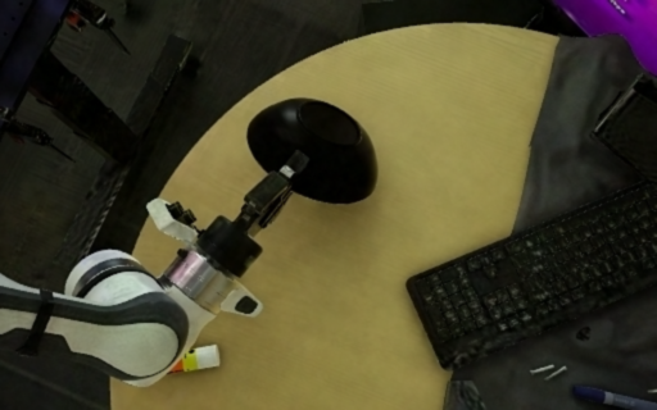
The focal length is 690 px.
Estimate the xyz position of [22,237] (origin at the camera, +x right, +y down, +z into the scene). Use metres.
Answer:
(-0.779, 0.083, 1.746)

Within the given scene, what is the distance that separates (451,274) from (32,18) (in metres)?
0.717

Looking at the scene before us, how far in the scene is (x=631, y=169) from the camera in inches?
40.63

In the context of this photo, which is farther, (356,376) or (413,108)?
(413,108)

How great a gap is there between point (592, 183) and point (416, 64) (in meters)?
0.323

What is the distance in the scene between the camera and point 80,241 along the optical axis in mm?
1611

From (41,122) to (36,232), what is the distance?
0.293 m

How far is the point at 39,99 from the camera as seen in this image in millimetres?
1243

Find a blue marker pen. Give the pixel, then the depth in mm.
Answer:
(621,402), 968 mm

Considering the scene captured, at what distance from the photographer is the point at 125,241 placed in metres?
1.747

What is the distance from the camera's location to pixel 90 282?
762 mm

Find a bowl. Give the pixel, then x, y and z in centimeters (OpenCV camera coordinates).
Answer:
(344, 150), at (2.1, -7.3, 91.4)

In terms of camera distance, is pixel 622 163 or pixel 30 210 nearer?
pixel 622 163

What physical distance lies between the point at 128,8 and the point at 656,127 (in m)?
1.393

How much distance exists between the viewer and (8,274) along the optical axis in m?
1.728

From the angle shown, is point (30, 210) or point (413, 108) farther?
point (30, 210)

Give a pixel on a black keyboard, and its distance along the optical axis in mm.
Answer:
(594,272), 991 mm

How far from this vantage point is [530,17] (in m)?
1.344

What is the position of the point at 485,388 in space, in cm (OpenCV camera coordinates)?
(22.5, 26.4, 98.3)

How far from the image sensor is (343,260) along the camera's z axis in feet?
3.337
